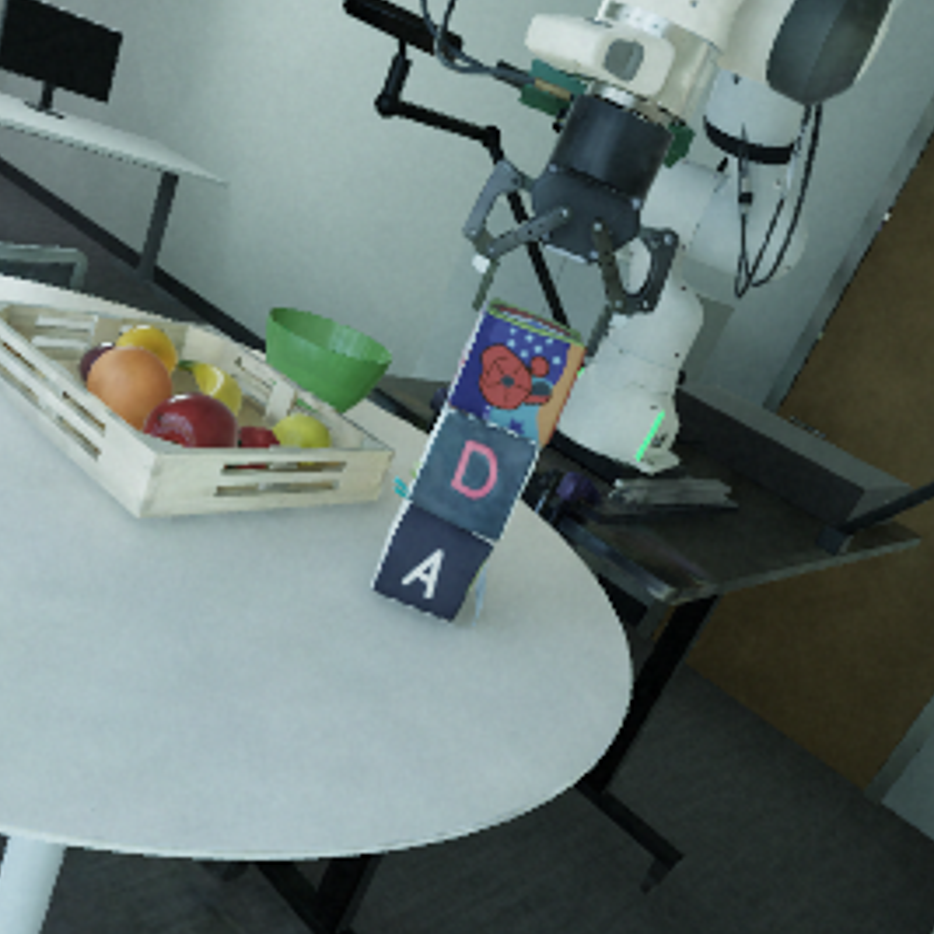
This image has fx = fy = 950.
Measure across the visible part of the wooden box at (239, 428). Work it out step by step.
Actual span ~ 33.6 cm
Edge pixels: (7, 400), (387, 446)
Apparent span = sqrt((387 - 7)**2 + (446 - 400)**2) = 383 px
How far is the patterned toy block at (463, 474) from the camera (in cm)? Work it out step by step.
Actual span ~ 8.4 cm
Edge pixels: (444, 518), (488, 419)
Apparent span = sqrt((488 - 444)**2 + (518 - 419)**2) = 108 px
Distance from the camera = focal length * actual span / apparent span = 950 * 8.4 / 108 = 73.9 cm
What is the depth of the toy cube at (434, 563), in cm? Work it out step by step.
Actual span ~ 8.6 cm
Edge pixels: (385, 544), (485, 584)
Apparent span = sqrt((485 - 385)**2 + (584 - 544)**2) = 108 px
Distance from the camera = focal length * actual span / apparent span = 950 * 8.6 / 108 = 75.6 cm
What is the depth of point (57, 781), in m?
0.462
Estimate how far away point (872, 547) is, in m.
1.749
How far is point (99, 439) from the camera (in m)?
0.744
